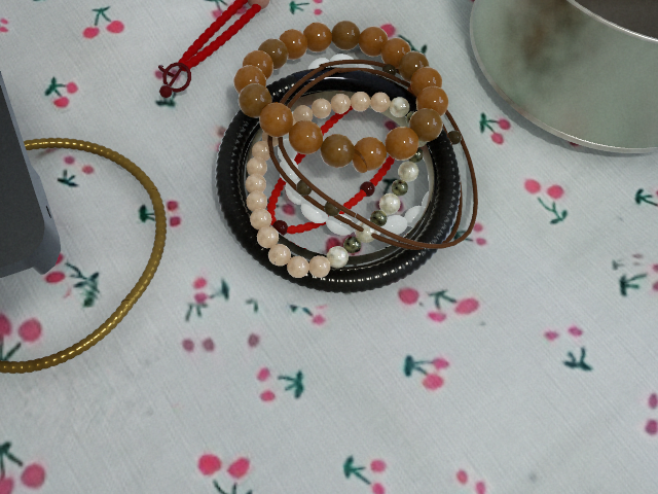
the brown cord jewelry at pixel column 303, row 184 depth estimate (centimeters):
24.2
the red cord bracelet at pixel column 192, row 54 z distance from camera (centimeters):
27.5
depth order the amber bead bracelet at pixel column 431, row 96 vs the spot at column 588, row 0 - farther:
spot at column 588, row 0
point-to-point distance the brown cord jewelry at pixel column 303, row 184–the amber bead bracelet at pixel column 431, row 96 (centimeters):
5.2
